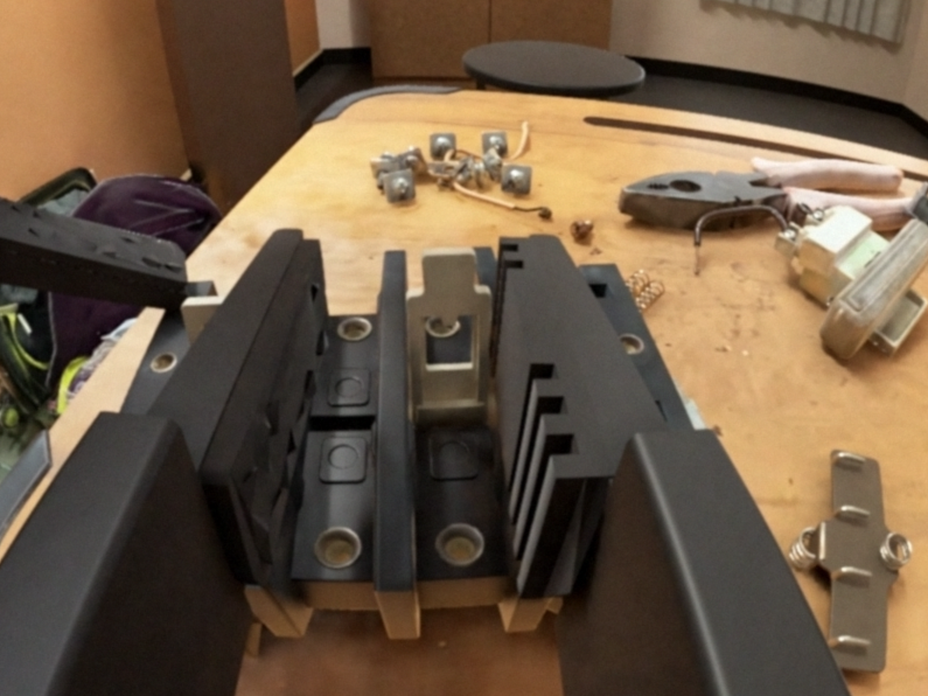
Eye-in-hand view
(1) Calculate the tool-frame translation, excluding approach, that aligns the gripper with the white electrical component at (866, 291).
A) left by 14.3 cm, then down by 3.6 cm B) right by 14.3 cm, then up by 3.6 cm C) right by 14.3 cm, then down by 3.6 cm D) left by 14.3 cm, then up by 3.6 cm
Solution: C
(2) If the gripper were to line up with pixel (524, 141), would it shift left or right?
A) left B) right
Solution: B
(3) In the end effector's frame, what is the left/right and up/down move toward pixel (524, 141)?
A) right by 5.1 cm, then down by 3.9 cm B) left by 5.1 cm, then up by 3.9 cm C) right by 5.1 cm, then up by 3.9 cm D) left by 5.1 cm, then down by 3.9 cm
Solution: A
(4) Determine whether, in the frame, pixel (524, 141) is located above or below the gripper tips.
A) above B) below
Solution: A
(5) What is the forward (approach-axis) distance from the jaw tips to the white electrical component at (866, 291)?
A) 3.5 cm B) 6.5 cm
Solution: B
